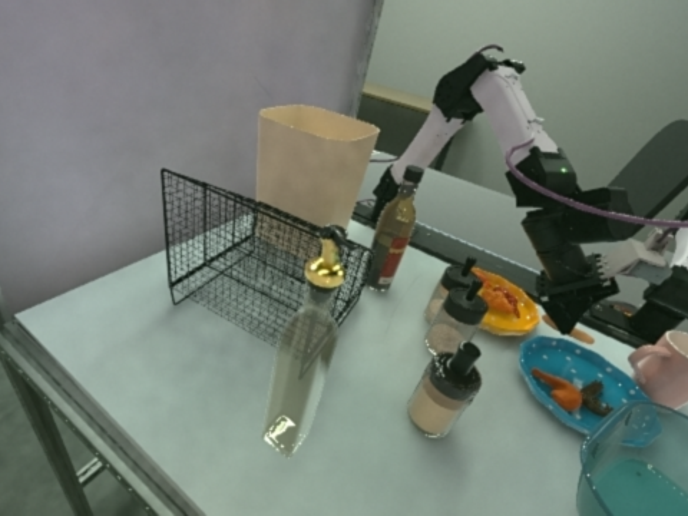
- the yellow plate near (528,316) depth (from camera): 0.751 m
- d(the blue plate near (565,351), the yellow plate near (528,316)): 0.091 m
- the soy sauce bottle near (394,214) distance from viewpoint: 0.631 m
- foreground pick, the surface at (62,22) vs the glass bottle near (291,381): the glass bottle near (291,381)
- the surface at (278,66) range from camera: 0.820 m
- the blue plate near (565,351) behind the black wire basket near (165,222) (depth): 0.216 m
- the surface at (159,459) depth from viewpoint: 0.369 m
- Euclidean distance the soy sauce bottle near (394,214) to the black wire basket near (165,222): 0.373 m
